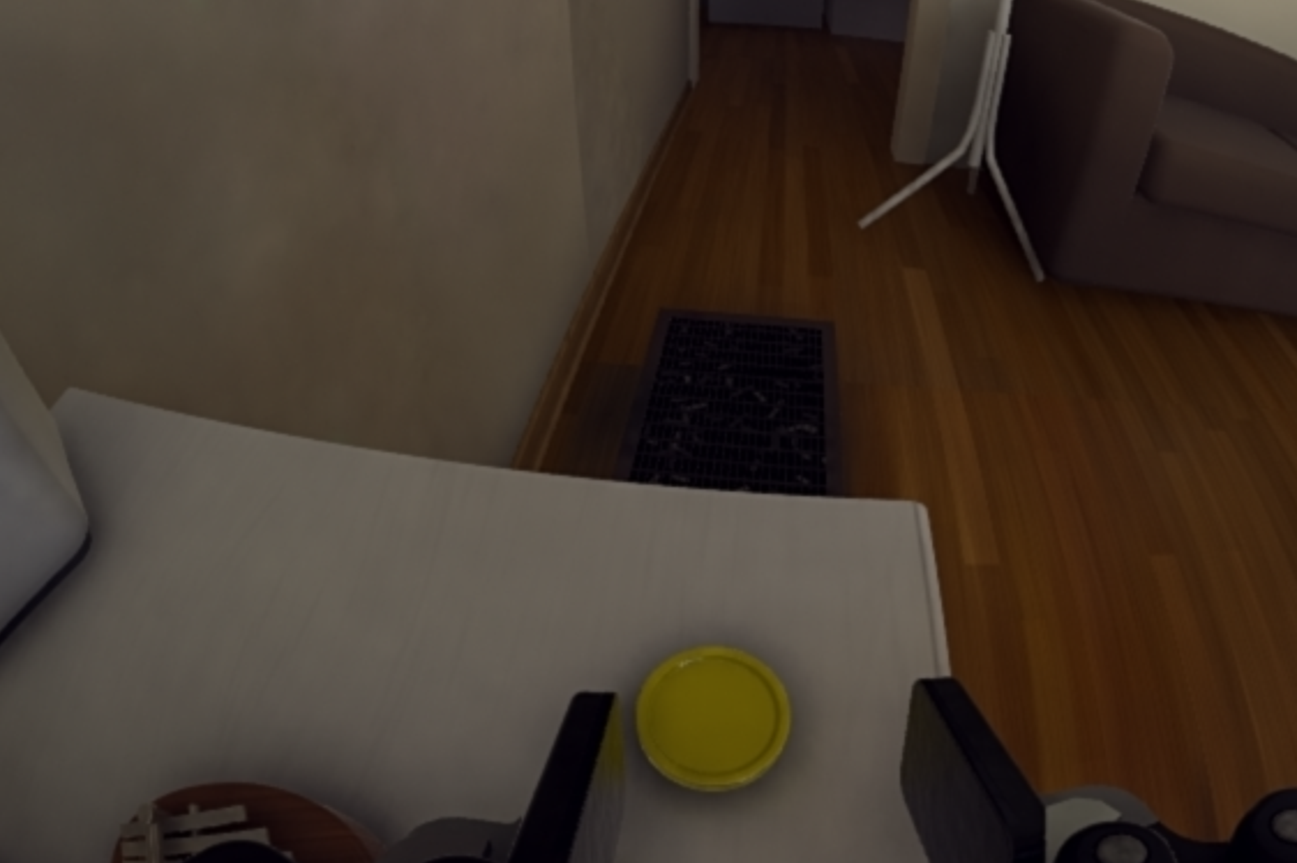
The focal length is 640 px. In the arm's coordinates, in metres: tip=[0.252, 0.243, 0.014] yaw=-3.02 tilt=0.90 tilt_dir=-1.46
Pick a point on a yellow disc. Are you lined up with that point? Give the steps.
Yellow disc: pixel (725, 695)
Going straight down, the gripper lands at: (747, 786)
Error right in the picture: about -0.005 m
Error up in the picture: about 0.019 m
Picture right, in the arm's axes = (cos(yaw), sin(yaw)) = (cos(-3.02), sin(-3.02)) = (-0.993, -0.121)
Picture up, in the arm's axes = (-sin(yaw), cos(yaw)) = (0.121, -0.993)
Move = error right * picture right + error up * picture up = -0.005 * (-0.993, -0.121) + 0.019 * (0.121, -0.993) = (0.007, -0.018) m
Target = tip + move = (0.252, 0.243) + (0.007, -0.018) = (0.259, 0.225) m
Length of the move = sqrt(0.007^2 + (-0.018)^2) = 0.019 m
Lined up (within 0.02 m)? 0.019 < 0.02, so yes
